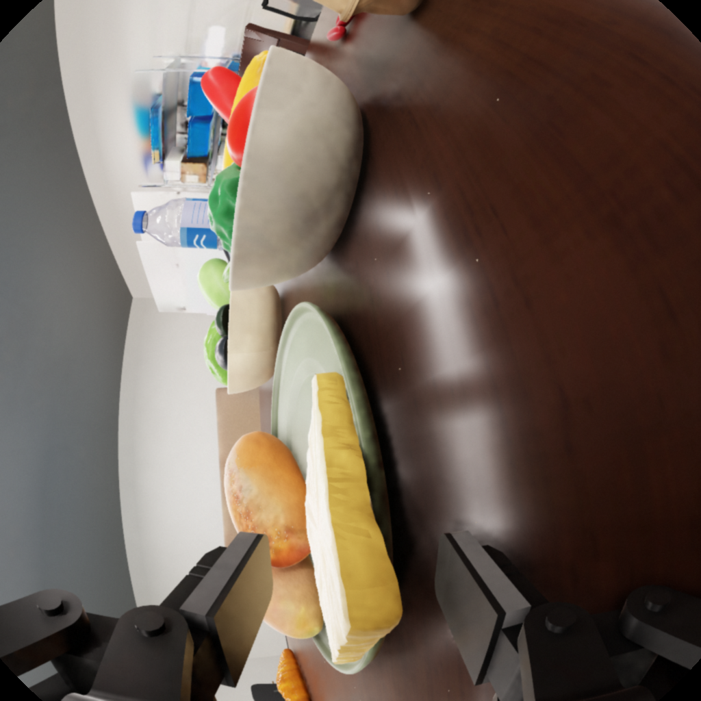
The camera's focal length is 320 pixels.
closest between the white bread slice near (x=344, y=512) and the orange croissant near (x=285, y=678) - the white bread slice
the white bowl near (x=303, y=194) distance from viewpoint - 13 cm
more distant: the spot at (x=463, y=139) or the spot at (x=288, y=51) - the spot at (x=288, y=51)
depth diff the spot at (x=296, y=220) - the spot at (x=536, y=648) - 12 cm
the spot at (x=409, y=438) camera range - 11 cm
